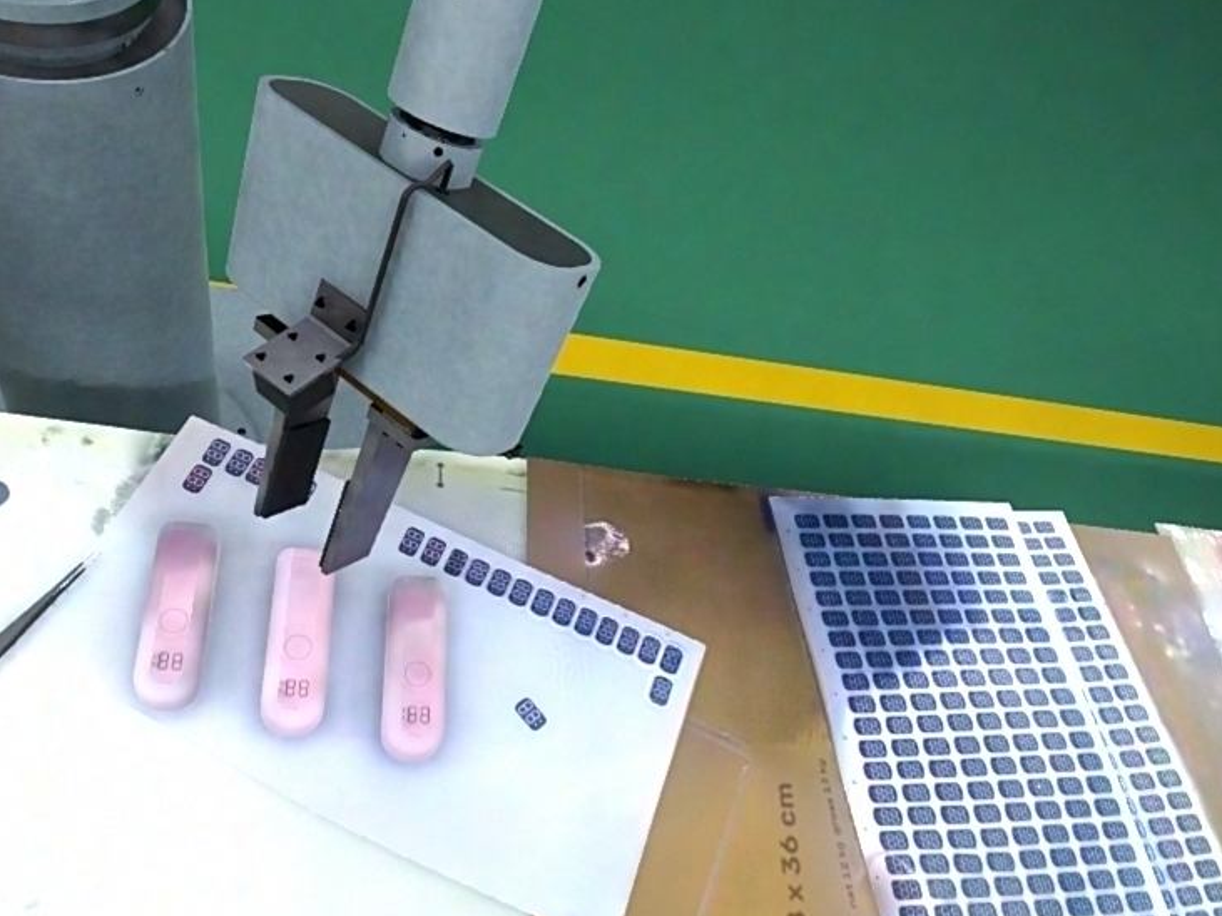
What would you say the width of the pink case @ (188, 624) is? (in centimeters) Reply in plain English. Roughly 3.1 centimetres.
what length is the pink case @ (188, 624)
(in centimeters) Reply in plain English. close to 9.7 centimetres
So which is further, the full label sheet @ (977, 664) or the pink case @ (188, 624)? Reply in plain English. Probably the full label sheet.
